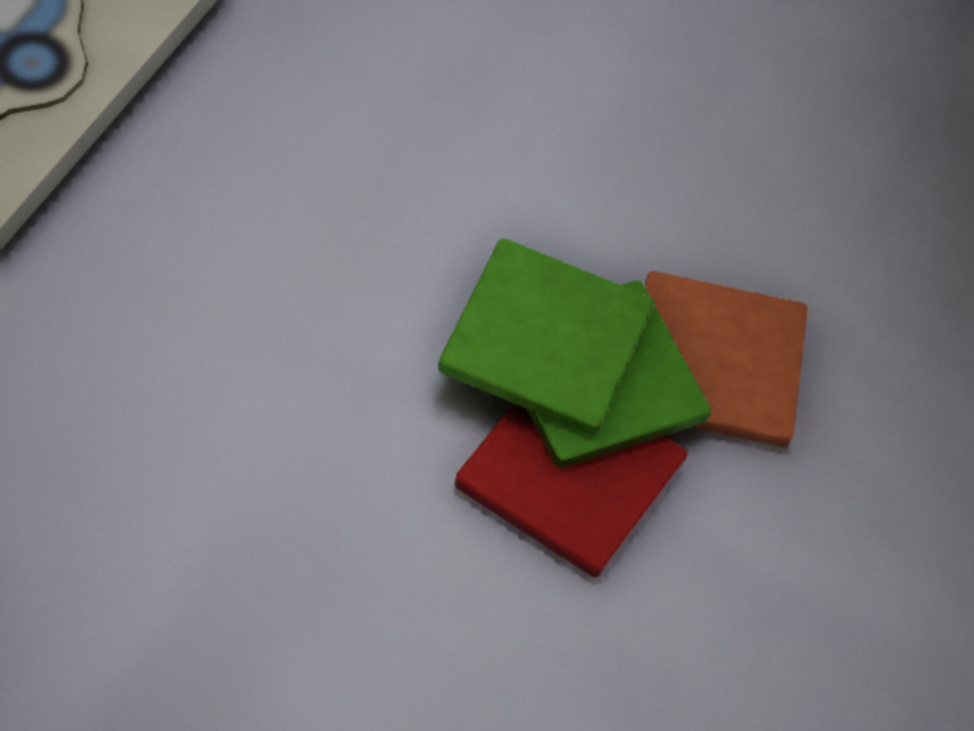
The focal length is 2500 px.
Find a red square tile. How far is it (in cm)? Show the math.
Pixel: (592, 506)
Opposite edges: (499, 421), (643, 516)
Span in pixels = √((643 − 499)² + (516 − 421)²) = 173 px
Real span ≈ 2.6 cm
Depth = focal length × real span ÷ span in pixels = 2500 × 2.6 ÷ 173 = 37.6 cm
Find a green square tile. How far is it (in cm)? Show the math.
Pixel: (571, 360)
Opposite edges: (467, 302), (626, 368)
Span in pixels = √((626 − 467)² + (368 − 302)²) = 172 px
Real span ≈ 2.6 cm
Depth = focal length × real span ÷ span in pixels = 2500 × 2.6 ÷ 172 = 37.8 cm
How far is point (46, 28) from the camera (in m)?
0.394
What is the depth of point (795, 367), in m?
0.386
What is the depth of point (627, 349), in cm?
37.5
